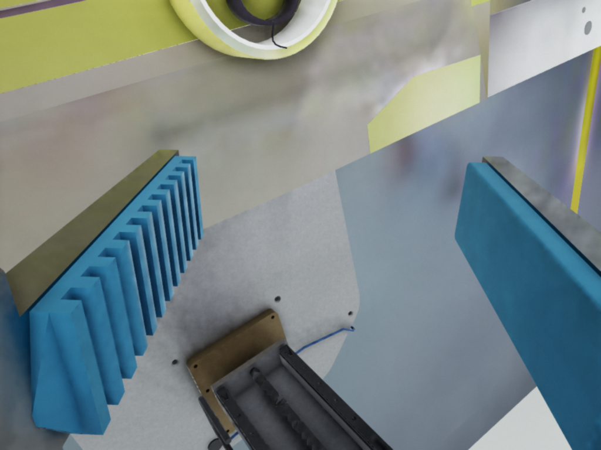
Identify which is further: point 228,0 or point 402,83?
point 402,83

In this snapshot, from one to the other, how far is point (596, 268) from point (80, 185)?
0.216 metres

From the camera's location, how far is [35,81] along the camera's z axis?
0.629ft

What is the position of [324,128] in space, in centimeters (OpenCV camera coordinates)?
(1.5, -6.0, 28.4)

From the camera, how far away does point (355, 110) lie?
0.961ft

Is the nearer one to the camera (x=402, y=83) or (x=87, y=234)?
(x=87, y=234)

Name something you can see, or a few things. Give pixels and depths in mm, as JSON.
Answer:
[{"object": "black ring", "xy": [282, 17], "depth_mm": 231}, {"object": "yellow tape roll", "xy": [196, 19], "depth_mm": 201}]

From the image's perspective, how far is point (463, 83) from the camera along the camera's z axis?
0.342 m

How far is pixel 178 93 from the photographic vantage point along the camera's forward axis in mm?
227

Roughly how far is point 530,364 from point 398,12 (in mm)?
277

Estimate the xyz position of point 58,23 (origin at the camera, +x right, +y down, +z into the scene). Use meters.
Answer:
(-0.100, -0.084, 0.190)

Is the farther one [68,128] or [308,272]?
[308,272]

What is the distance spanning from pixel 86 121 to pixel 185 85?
50mm

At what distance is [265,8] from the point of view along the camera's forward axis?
0.778ft

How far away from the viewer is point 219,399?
2.329 feet

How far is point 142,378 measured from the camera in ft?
2.278

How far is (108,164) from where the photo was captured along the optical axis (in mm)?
219

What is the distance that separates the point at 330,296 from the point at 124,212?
0.823 metres
